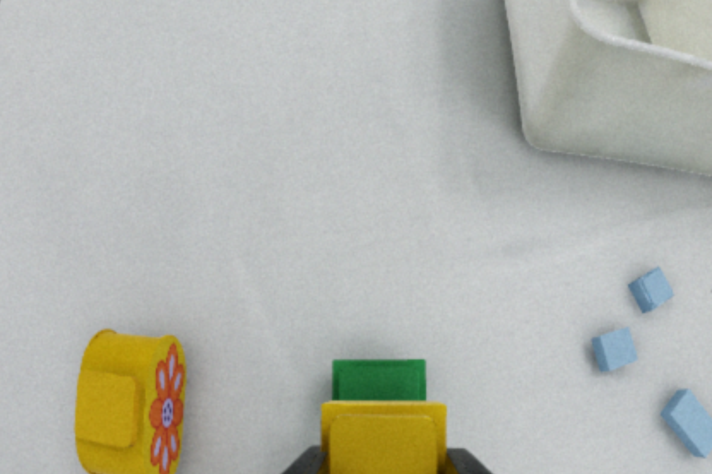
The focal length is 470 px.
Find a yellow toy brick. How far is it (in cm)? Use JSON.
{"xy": [406, 468], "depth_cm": 11.0}
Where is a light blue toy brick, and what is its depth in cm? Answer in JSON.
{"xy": [685, 421], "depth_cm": 18.2}
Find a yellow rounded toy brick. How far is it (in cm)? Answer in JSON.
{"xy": [134, 409], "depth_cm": 15.3}
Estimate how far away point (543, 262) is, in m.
0.208
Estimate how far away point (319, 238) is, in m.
0.210
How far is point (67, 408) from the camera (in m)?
0.193
